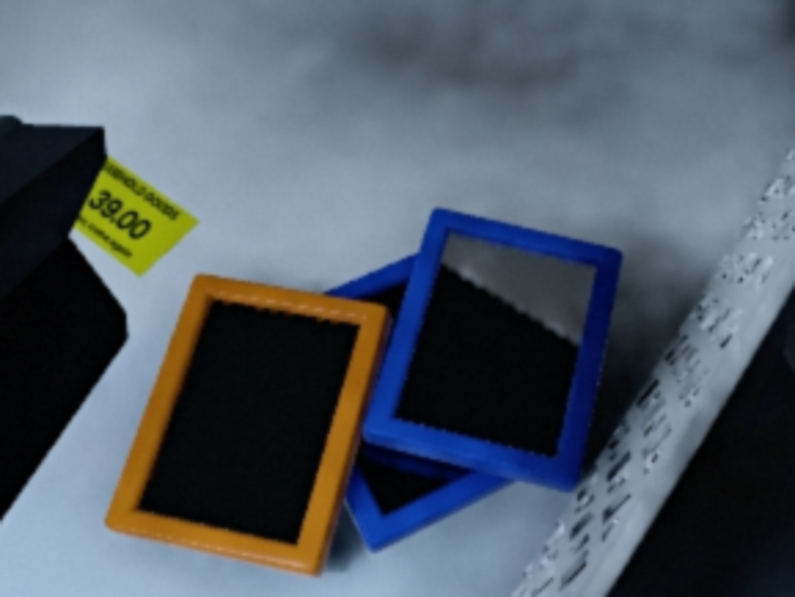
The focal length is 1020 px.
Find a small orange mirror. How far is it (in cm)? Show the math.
Pixel: (279, 359)
Edges: (212, 555), (285, 288)
Apparent size = sqrt((285 - 212)^2 + (555 - 288)^2) = 277 px
Physical size ≈ 5.2 cm
Depth = focal length * physical size / apparent size = 1020 * 5.2 / 277 = 19.1 cm
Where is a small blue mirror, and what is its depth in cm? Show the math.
Pixel: (524, 389)
Edges: (396, 322), (599, 373)
Apparent size = sqrt((599 - 396)^2 + (373 - 322)^2) = 209 px
Physical size ≈ 4.1 cm
Depth = focal length * physical size / apparent size = 1020 * 4.1 / 209 = 20.0 cm
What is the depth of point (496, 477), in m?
0.192
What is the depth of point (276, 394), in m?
0.195
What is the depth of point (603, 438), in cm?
20.3
